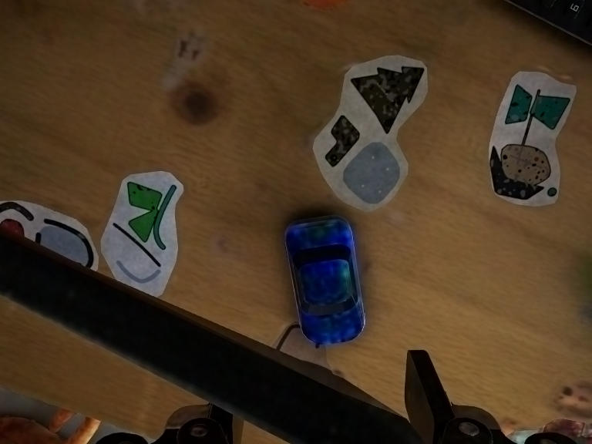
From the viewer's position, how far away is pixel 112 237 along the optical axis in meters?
0.271

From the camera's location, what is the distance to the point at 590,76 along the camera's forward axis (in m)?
0.246

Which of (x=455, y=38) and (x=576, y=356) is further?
(x=576, y=356)

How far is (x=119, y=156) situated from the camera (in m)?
0.258

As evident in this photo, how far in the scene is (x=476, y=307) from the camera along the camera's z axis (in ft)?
0.927

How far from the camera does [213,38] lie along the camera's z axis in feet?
0.793

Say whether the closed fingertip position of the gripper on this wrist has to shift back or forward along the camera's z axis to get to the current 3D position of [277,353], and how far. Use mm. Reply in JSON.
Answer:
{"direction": "back", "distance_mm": 152}

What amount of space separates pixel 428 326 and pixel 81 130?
0.650ft

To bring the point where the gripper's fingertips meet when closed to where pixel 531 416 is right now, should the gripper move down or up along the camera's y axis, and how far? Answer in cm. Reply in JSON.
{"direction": "down", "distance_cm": 5.8}

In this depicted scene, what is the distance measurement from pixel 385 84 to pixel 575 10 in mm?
81

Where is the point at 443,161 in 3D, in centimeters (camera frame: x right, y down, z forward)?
(7.0, -2.9, 25.9)

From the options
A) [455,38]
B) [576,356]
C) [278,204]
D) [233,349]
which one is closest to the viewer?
[233,349]

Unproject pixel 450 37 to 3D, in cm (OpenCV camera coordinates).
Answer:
(6.8, -8.2, 24.1)

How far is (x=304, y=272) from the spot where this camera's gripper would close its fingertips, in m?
0.067

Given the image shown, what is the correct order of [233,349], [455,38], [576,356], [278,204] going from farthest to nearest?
[576,356], [278,204], [455,38], [233,349]

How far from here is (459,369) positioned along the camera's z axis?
294mm

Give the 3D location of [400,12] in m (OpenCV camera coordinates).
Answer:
(0.046, -0.091, 0.238)

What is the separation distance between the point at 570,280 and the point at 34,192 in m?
0.270

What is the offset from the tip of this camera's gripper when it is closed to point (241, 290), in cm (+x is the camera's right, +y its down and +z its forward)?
(-3.8, -1.5, 8.9)

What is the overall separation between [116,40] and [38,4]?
0.035 meters

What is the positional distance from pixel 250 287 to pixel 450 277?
10.2 centimetres

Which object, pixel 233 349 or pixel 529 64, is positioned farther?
pixel 529 64

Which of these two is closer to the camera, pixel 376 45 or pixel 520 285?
pixel 376 45

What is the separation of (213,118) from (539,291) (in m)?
0.186

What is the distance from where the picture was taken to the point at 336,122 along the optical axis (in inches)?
9.96

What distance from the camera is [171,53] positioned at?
0.799 ft

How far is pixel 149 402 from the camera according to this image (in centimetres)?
30.0
